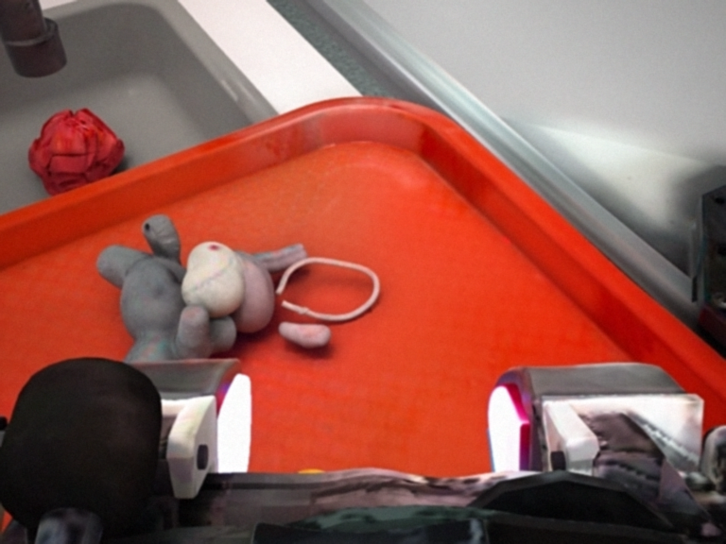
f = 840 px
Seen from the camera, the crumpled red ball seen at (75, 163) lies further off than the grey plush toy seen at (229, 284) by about 165 millimeters.
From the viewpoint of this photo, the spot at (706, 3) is 476 millimeters away.
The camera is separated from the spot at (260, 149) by 389 millimeters.
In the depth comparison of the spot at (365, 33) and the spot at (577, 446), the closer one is the spot at (577, 446).
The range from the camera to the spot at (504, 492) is 108 millimeters.
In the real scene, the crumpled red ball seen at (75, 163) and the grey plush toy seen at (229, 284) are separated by 207 millimeters, point to point.
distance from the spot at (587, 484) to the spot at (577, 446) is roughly 10 millimeters
